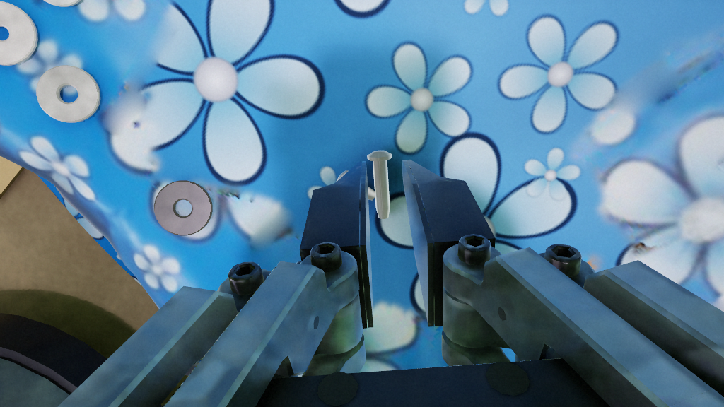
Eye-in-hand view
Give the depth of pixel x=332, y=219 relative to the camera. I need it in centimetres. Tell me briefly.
Looking through the camera, pixel x=332, y=219 is about 8.9 cm away.
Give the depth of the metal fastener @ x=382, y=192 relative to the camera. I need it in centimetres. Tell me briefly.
Looking through the camera, the metal fastener @ x=382, y=192 is about 14.6 cm away.
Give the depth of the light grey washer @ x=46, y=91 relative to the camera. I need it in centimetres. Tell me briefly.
Looking through the camera, the light grey washer @ x=46, y=91 is about 13.5 cm away.
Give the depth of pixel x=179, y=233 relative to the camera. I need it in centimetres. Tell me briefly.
Looking through the camera, pixel x=179, y=233 is about 14.5 cm away.
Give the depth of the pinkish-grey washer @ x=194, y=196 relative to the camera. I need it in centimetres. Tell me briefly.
Looking through the camera, the pinkish-grey washer @ x=194, y=196 is about 14.5 cm away.
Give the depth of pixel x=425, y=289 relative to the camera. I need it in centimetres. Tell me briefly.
Looking through the camera, pixel x=425, y=289 is about 8.8 cm away.
